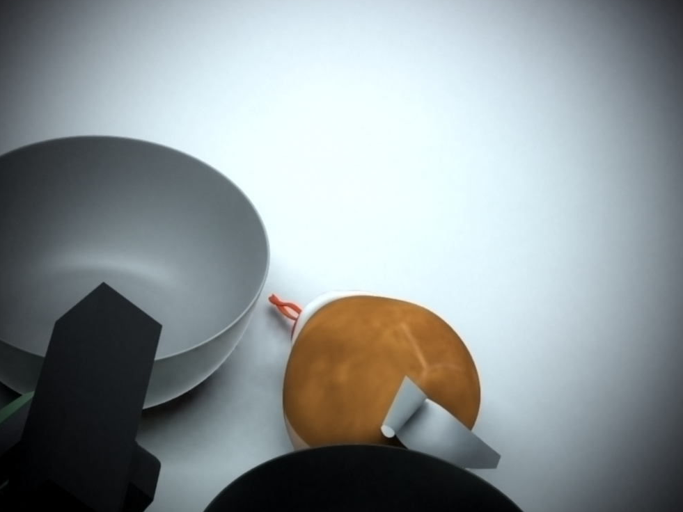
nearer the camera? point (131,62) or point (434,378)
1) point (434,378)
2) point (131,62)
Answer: 1
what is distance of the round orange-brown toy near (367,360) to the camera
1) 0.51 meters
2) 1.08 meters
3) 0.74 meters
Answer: 2
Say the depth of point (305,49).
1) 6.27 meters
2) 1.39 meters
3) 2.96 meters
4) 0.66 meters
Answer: 2
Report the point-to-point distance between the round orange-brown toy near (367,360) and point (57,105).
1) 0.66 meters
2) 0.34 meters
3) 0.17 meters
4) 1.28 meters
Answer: 2
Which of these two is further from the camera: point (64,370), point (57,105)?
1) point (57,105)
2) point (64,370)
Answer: 1
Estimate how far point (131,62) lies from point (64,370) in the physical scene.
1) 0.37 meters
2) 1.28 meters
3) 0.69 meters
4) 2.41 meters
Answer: 3
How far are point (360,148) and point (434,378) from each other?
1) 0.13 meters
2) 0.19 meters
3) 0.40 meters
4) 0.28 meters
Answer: 4
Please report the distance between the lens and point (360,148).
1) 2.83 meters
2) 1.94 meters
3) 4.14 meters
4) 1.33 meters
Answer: 4
